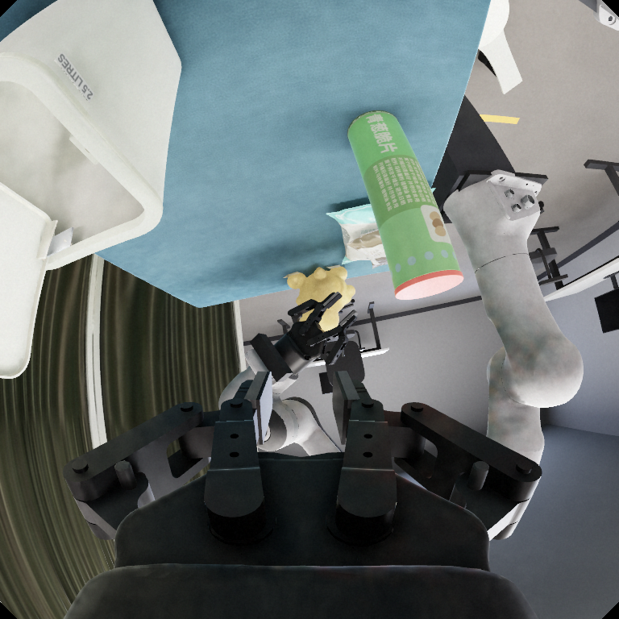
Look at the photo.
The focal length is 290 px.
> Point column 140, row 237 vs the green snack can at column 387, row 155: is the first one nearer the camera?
no
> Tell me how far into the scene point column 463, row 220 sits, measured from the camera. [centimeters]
about 45 cm
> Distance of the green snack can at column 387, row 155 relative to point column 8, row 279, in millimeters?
about 335 mm
